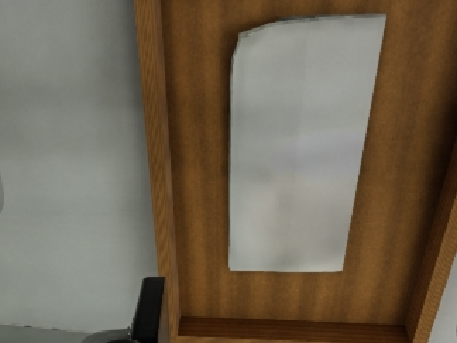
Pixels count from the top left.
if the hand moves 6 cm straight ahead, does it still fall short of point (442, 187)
Yes.
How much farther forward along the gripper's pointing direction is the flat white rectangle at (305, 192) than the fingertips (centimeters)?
10.7 cm.
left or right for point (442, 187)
Right.
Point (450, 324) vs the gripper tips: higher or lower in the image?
Lower.
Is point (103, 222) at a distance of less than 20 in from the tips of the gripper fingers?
Yes.
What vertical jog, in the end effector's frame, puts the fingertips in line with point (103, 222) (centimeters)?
2.4 cm down.
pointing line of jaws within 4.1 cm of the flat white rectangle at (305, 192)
Yes.
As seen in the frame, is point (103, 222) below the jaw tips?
No.
